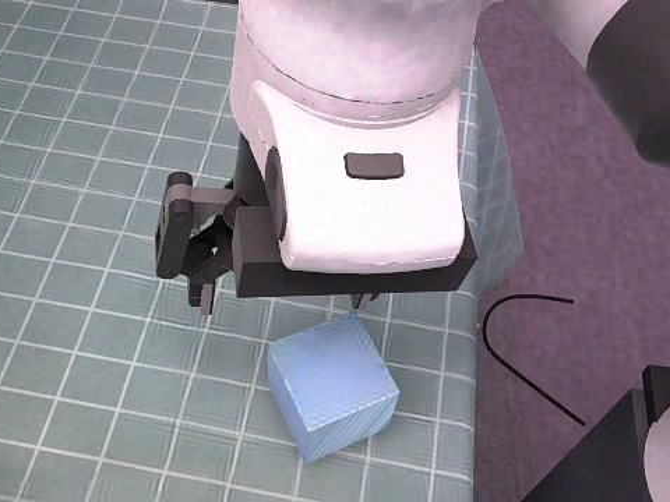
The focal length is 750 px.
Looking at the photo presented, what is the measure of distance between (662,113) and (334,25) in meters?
0.101

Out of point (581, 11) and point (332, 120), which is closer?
point (581, 11)

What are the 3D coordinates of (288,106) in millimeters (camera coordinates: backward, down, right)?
(-263, -50, -16)

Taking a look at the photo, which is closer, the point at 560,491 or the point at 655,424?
the point at 655,424

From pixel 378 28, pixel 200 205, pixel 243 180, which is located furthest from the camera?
pixel 200 205

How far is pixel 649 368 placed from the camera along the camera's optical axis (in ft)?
1.965

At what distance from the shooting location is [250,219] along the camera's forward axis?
279 mm

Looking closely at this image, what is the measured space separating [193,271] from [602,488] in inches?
16.90

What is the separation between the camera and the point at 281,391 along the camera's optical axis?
1.767ft

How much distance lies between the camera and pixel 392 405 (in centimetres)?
53.0

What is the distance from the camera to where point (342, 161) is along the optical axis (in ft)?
0.858

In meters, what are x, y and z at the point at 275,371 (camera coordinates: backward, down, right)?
(-0.532, 0.085, -0.042)

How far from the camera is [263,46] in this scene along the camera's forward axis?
25.9 centimetres

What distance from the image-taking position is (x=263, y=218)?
280mm

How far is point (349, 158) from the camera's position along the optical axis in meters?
0.261

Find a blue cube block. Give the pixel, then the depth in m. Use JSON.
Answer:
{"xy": [334, 407], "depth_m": 0.505}

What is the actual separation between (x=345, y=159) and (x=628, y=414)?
441 mm
